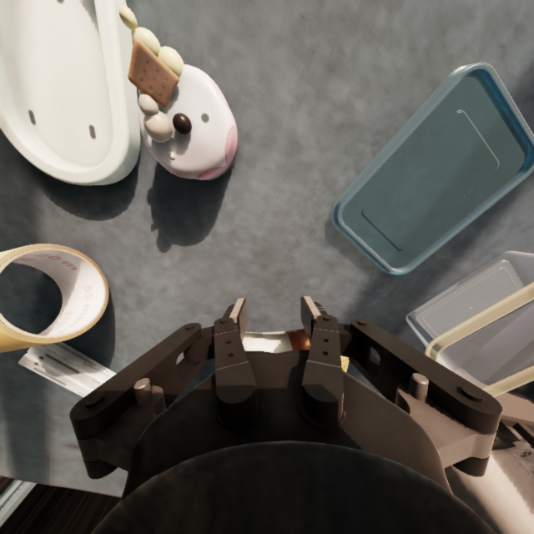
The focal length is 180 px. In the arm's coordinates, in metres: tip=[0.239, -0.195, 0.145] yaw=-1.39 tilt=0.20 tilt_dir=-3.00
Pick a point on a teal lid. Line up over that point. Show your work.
Teal lid: pixel (444, 158)
Spot straight below the gripper: (273, 278)
Error right in the image ≈ 0.147 m
Error up in the image ≈ 0.112 m
Image right, in the arm's axes = (cos(yaw), sin(yaw)) = (cos(-1.39), sin(-1.39)) = (0.180, -0.984)
Image up, in the arm's axes = (-sin(yaw), cos(yaw)) = (0.984, 0.180)
Move = error right × image right + error up × image up = 0.147 × (0.180, -0.984) + 0.112 × (0.984, 0.180) = (0.137, -0.124) m
Goal = tip + move = (0.239, -0.195) + (0.137, -0.124) = (0.376, -0.319) m
Distance to move = √(0.137² + (-0.124)²) = 0.185 m
Already lined up (within 0.02 m)? 0.185 ≥ 0.02, so no
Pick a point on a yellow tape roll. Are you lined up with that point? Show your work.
Yellow tape roll: pixel (88, 309)
Spot straight below the gripper: (273, 278)
Error right in the image ≈ -0.203 m
Error up in the image ≈ -0.022 m
Image right, in the arm's axes = (cos(yaw), sin(yaw)) = (cos(-1.39), sin(-1.39)) = (0.180, -0.984)
Image up, in the arm's axes = (-sin(yaw), cos(yaw)) = (0.984, 0.180)
Move = error right × image right + error up × image up = -0.203 × (0.180, -0.984) + (-0.022) × (0.984, 0.180) = (-0.058, 0.196) m
Goal = tip + move = (0.239, -0.195) + (-0.058, 0.196) = (0.181, 0.001) m
Distance to move = √((-0.058)² + 0.196²) = 0.204 m
Lined up (within 0.02 m)? 0.204 ≥ 0.02, so no
